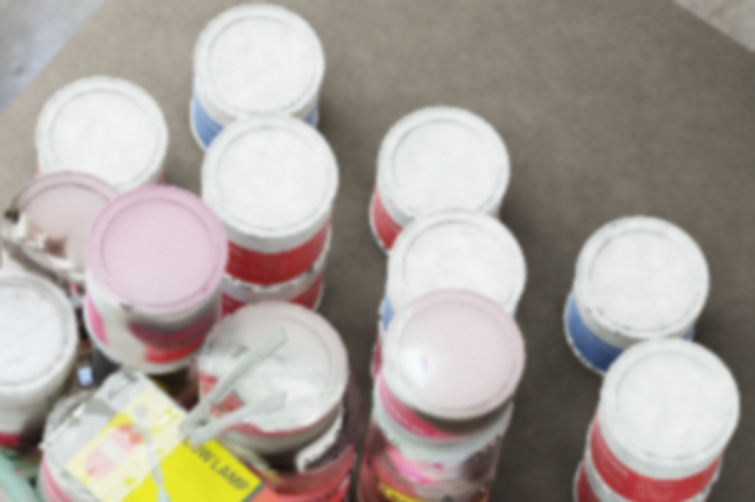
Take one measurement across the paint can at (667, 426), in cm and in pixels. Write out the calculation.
Real span: about 10.6 cm
Edges: (598, 403), (725, 445)
Span in the image = sqrt((725 - 598)^2 + (445 - 403)^2) = 134 px
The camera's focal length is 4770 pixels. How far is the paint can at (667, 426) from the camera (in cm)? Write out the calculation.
Distance from the camera = focal length * real span / span in the image = 4770 * 10.6 / 134 = 377.3 cm
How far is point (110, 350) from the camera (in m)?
3.787
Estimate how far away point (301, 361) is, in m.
3.752
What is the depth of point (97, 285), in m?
3.694
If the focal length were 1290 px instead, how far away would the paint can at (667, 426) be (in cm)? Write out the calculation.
Distance from the camera = focal length * real span / span in the image = 1290 * 10.6 / 134 = 102.0 cm
